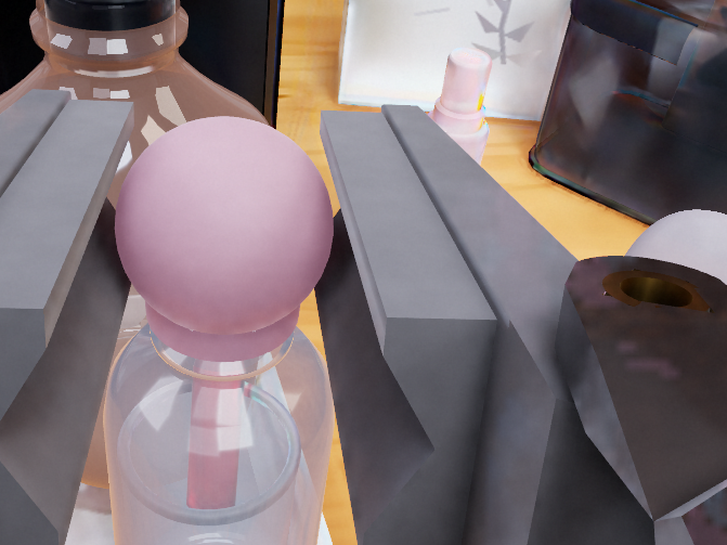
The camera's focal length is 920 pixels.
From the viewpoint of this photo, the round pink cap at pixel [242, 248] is 9.5 centimeters away.
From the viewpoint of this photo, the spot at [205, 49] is 32.5 centimeters away.
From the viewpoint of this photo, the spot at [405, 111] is 11.0 centimeters away.
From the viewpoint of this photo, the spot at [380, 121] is 10.8 centimeters away.
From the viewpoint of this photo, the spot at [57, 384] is 7.6 centimeters away.
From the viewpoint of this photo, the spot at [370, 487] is 7.1 centimeters away.
